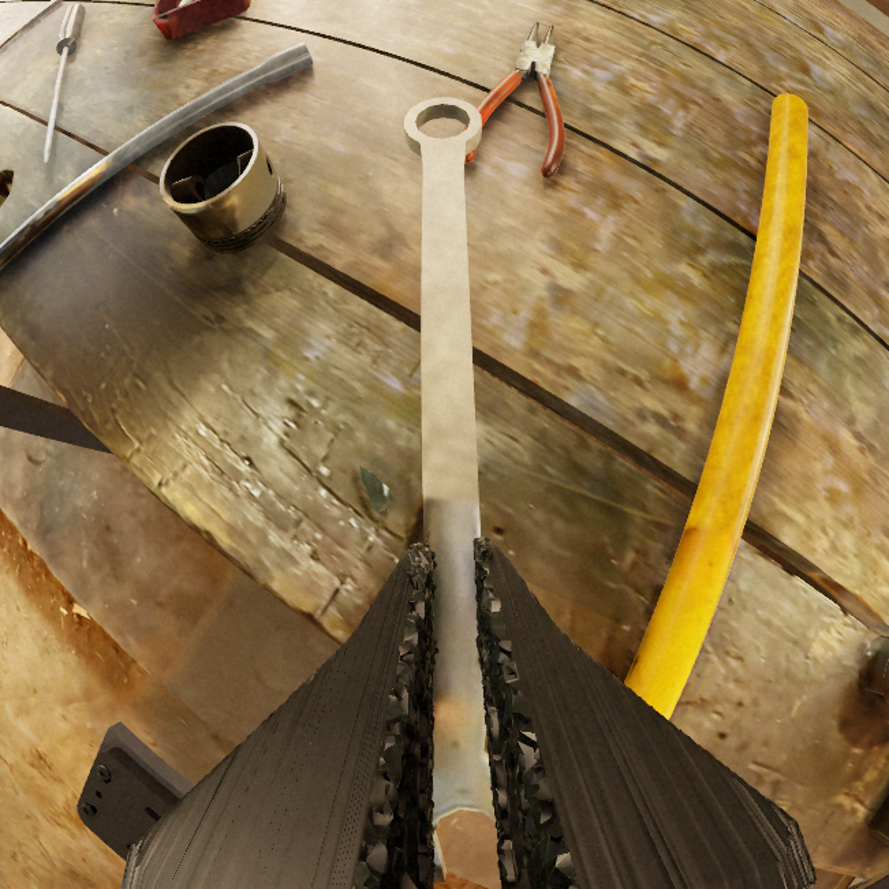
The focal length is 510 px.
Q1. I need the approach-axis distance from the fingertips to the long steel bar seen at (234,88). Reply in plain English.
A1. 25.8 cm or so.

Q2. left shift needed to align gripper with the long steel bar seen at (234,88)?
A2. Yes.

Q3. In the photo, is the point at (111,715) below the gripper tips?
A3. Yes.

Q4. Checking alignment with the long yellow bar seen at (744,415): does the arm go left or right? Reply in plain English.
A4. Pretty sure it's right.

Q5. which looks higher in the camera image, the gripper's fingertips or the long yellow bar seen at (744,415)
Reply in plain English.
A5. In the camera image, the long yellow bar seen at (744,415) appears higher than the gripper's fingertips.

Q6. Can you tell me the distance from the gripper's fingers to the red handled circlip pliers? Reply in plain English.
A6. The red handled circlip pliers are 30.3 cm away.

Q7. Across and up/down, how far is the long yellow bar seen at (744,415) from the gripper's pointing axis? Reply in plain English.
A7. The in-plane displacement from the gripper axis to the long yellow bar seen at (744,415) amounts to 12.7 cm right and 2.3 cm down.

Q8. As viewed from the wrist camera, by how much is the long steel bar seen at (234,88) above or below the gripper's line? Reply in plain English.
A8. 13.3 cm up in the tool frame.

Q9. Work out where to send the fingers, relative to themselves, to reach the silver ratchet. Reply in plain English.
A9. Should be 21.6 cm right, 12.0 cm down and 1.6 cm forward.

